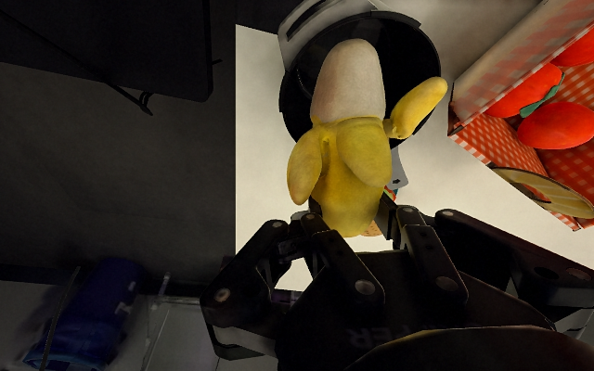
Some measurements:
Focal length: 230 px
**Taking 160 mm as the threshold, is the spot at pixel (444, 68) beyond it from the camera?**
yes

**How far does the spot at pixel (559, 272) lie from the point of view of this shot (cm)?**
7.8 cm

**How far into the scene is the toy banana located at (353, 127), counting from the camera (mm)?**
128 mm

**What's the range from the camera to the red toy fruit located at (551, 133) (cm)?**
20.7 cm

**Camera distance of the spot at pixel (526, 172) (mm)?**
164 mm

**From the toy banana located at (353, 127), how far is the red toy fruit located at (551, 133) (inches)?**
8.5 in

